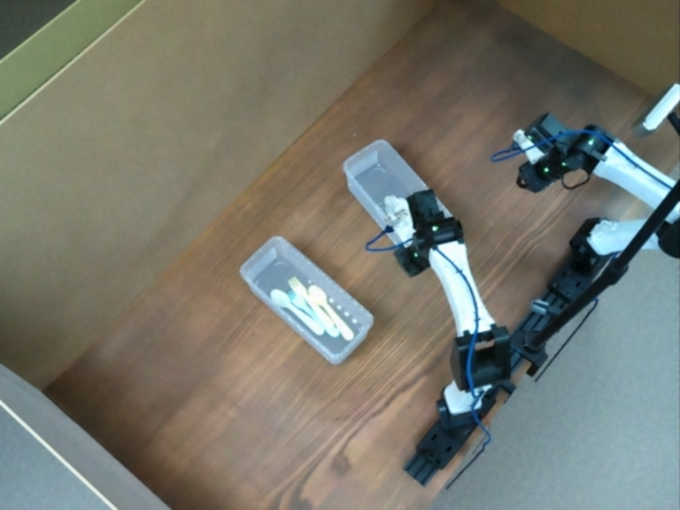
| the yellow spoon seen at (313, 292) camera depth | 1.9m |
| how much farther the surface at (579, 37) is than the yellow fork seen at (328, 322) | 0.3m |
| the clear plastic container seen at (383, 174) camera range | 2.0m |
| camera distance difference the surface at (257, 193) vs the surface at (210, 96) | 0.4m |
